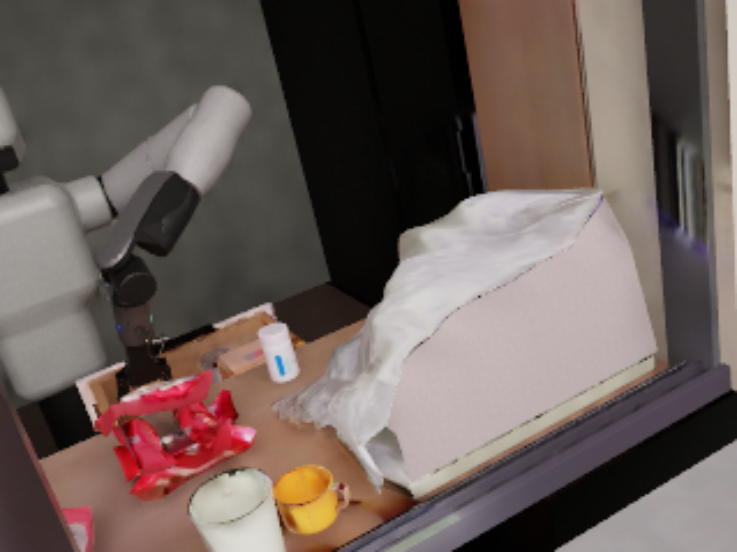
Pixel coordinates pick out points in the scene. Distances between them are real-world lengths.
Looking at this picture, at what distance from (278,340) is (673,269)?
0.55 m

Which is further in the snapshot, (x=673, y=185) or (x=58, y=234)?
(x=58, y=234)

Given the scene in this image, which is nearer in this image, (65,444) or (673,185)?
(673,185)

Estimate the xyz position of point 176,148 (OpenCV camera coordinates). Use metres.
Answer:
(-0.308, -0.203, 1.184)

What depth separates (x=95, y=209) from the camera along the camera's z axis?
1.36 metres

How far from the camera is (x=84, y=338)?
1.38 metres

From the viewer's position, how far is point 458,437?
836 mm

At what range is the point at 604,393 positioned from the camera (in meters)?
0.94

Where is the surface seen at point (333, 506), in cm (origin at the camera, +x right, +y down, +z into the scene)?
(-3.9, 25.5, 82.2)

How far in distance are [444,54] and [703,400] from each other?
171.9cm

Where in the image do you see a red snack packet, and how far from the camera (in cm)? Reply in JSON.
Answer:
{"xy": [206, 437], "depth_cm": 93.4}

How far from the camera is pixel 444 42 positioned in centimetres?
236.0

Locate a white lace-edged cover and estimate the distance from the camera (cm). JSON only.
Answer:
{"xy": [486, 349], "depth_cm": 82.3}

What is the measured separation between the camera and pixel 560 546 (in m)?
0.85

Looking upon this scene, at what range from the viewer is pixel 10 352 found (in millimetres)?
1324

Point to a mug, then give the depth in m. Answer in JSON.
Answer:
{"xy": [250, 518], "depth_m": 0.713}

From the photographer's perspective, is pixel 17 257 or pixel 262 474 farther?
pixel 17 257

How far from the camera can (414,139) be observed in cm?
273.3

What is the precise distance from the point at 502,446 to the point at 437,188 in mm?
1907

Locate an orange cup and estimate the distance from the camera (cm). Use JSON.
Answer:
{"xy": [313, 493], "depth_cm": 86.7}

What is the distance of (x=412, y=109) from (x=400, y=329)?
1.99m
